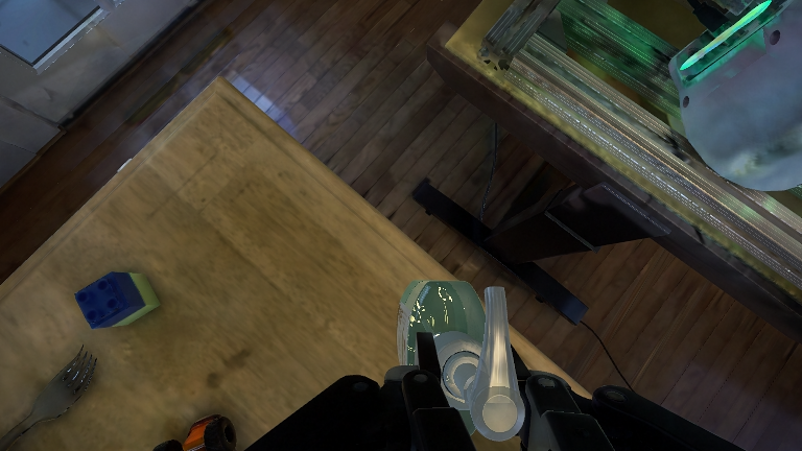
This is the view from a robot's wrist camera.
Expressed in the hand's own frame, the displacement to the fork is 12 inches to the left, 4 inches down and 5 inches forward.
